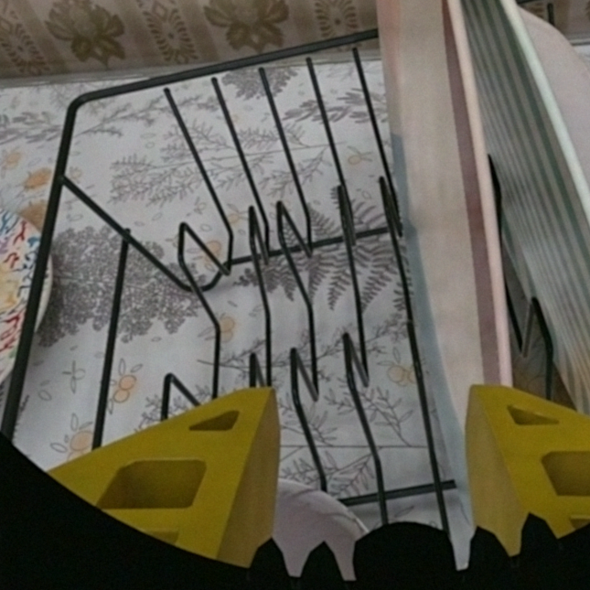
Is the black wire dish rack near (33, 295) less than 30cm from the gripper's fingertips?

yes

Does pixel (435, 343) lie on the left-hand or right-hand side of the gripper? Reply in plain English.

It's right for pixel (435, 343).

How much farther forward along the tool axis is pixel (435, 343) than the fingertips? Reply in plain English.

Roughly 18.1cm ahead of the tips.

